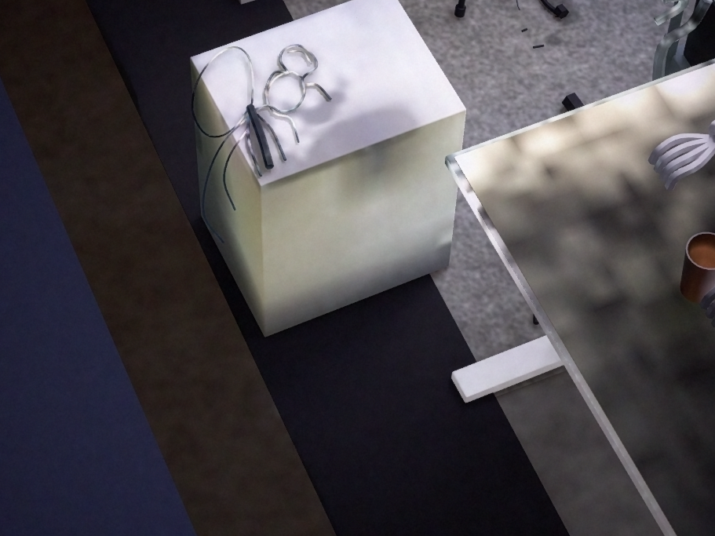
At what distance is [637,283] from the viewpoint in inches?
145.13

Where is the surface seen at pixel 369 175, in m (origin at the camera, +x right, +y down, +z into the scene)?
(0.024, -0.185, 4.161)

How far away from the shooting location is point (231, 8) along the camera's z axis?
16.399 feet

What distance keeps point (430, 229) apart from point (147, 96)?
82.3 cm

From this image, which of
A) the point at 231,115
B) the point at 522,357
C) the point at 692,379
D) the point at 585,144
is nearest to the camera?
the point at 692,379

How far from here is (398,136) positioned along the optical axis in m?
4.094

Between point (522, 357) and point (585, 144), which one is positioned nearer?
point (585, 144)

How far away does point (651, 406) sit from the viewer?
11.653 feet

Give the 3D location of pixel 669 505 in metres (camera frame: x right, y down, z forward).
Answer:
(0.515, 0.392, 3.450)

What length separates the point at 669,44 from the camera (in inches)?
161.89

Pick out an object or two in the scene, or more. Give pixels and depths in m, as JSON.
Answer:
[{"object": "white box", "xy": [314, 232], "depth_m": 4.242}, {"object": "brown cup", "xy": [709, 268], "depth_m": 3.673}]

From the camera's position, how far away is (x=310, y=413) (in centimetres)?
439.9

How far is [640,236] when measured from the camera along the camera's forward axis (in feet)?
12.275

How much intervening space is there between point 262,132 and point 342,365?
0.638 m

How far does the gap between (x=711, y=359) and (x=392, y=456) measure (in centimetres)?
94.7

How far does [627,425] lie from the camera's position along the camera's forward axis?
3.530 meters

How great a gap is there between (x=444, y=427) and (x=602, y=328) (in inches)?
32.46

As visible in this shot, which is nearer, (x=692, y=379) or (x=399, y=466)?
(x=692, y=379)
